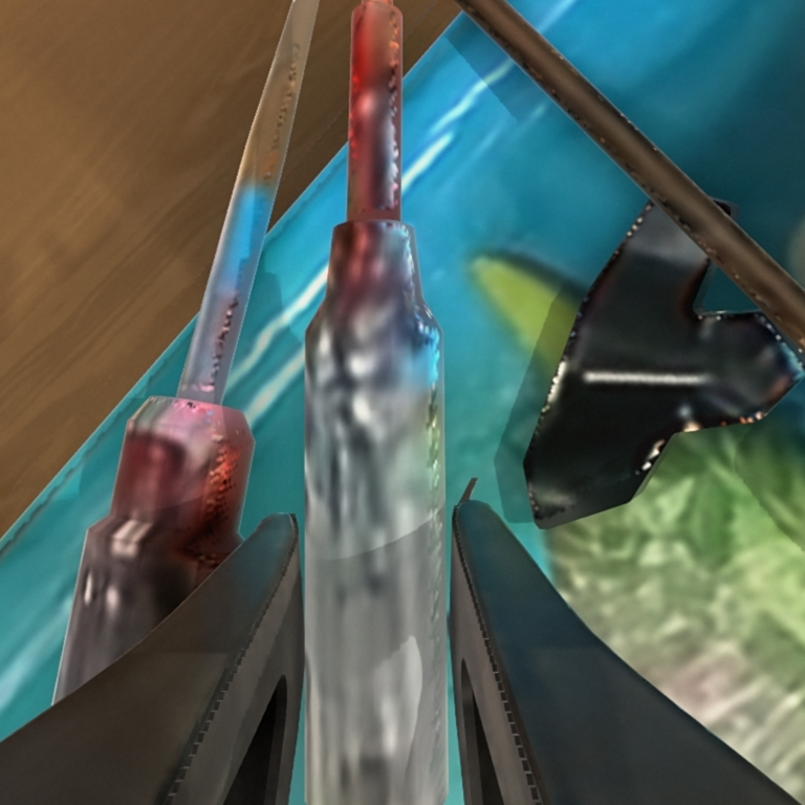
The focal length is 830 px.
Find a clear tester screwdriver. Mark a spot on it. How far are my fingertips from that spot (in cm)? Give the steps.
Where the fingertips would meet: pixel (378, 545), depth: about 10.2 cm
Clear tester screwdriver: pixel (392, 397), depth: about 9.2 cm
Ahead = object depth - fingertip depth = 9.2 - 10.2 = -1.0 cm
Right of the fingertips: about 0.2 cm
Down from the fingertips: about -1.8 cm
Total distance = sqrt(ahead^2 + right^2 + down^2) = sqrt((-1.0)^2 + 0.2^2 + (-1.8)^2) = 2.1 cm
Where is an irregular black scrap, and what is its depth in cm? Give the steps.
Location: (654, 320)
Edges: (527, 488), (705, 310)
Span in the image = sqrt((705 - 527)^2 + (488 - 310)^2) = 252 px
Real span: about 3.7 cm
Distance = focal length * real span / span in the image = 830 * 3.7 / 252 = 12.2 cm
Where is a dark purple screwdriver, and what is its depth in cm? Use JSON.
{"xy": [156, 528], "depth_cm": 11.4}
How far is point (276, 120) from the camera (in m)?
0.131
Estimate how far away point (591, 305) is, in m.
0.125
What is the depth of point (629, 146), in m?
0.122
